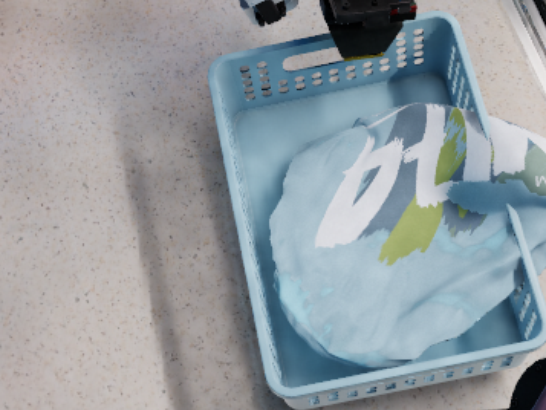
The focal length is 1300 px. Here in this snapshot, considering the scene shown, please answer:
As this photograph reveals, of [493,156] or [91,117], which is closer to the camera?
[493,156]

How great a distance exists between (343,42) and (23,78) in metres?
0.328

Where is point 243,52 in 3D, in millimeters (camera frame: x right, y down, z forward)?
(-24, -126, 1071)

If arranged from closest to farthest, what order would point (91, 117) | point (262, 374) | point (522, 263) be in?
point (522, 263) < point (262, 374) < point (91, 117)

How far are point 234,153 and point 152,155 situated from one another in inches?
3.99

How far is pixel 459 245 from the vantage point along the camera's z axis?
1013 mm

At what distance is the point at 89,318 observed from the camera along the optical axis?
1.080 m

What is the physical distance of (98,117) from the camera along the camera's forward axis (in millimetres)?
1173

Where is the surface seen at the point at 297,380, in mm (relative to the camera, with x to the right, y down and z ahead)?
(19, 138, 1036)

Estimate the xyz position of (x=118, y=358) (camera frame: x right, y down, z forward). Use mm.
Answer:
(-126, 125, 1063)

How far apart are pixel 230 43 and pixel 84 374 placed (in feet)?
1.131

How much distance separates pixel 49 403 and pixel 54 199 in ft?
0.610

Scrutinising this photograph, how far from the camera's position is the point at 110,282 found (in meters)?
1.095

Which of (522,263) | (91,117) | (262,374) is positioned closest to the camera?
(522,263)

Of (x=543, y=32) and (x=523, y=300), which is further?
(x=543, y=32)

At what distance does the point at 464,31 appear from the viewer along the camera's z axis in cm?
121.3

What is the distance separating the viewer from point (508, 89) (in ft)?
3.879

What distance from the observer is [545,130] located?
116.1cm

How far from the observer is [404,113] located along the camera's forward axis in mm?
1078

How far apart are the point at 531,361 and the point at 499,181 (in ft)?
0.527

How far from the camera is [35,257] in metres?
1.107

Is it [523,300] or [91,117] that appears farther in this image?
[91,117]

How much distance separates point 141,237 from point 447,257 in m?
0.268
